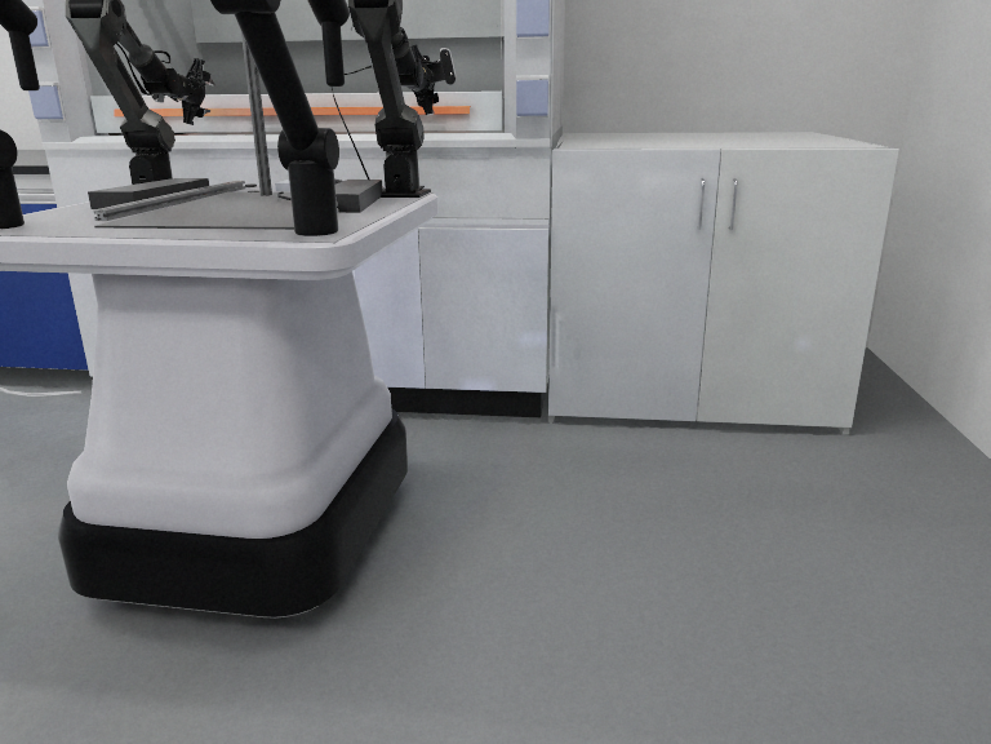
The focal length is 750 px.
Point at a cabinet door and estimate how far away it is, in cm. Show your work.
Position in the image: (488, 275)
Endpoints: (481, 389), (483, 228)
Size in the image = √((483 − 481)² + (389 − 228)²) = 161 px
Real size ≈ 49.2 cm
Distance = focal length × real size / size in the image = 750 × 49.2 / 161 = 229.2 cm
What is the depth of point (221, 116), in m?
2.18
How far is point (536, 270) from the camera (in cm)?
216.0
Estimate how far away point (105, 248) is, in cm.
121.1
